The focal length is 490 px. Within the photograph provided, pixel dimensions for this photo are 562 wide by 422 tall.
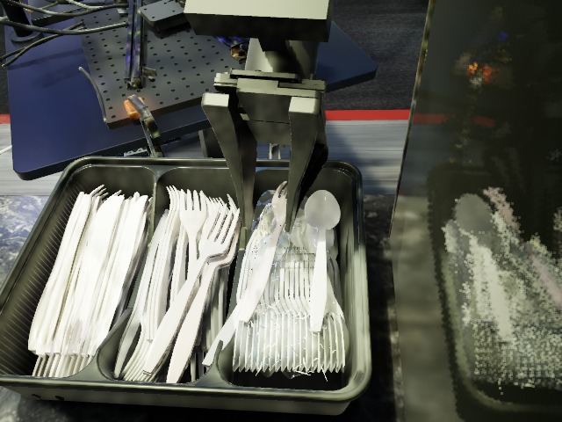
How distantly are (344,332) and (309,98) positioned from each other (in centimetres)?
18.0

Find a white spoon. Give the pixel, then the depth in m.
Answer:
[324, 220], 0.462 m

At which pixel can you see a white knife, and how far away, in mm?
[119, 354], 399 mm

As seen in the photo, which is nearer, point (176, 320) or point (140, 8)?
point (176, 320)

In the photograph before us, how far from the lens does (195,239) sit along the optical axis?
0.472 meters

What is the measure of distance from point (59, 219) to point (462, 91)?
1.286 feet

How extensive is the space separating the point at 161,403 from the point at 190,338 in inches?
2.40

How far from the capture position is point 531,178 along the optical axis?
0.164 meters

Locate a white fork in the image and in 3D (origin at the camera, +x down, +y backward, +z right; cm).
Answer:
(254, 286), at (6.2, -40.9, -2.2)

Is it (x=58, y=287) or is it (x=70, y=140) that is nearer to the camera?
(x=58, y=287)

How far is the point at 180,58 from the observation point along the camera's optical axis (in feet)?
2.852

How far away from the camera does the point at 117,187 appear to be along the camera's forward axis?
533 mm

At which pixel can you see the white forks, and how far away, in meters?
(165, 330), 0.397 meters

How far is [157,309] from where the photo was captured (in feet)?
1.365

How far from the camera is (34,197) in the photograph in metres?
0.584

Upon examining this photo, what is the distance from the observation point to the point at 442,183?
0.938 feet

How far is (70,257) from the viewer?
46.2 centimetres

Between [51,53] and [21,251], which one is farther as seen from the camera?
[51,53]

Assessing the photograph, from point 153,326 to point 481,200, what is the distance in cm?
29.1

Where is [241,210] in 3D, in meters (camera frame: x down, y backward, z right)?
(0.000, -0.408, -0.032)

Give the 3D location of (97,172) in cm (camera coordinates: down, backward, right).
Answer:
(-4.0, -52.2, -19.4)
